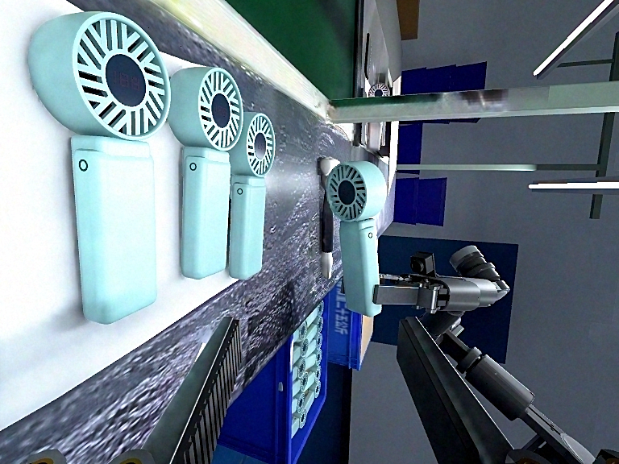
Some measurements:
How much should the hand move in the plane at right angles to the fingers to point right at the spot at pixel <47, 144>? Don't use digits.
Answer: Left one hundred forty-seven millimetres, up eighty-two millimetres
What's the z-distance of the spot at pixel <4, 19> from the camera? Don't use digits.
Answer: One hundred fifty-six millimetres
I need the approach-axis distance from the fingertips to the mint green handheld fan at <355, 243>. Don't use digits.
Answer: Two hundred twelve millimetres
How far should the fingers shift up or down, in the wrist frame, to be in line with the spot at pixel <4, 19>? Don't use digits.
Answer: Up one hundred forty millimetres
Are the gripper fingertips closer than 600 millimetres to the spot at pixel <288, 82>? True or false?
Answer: True
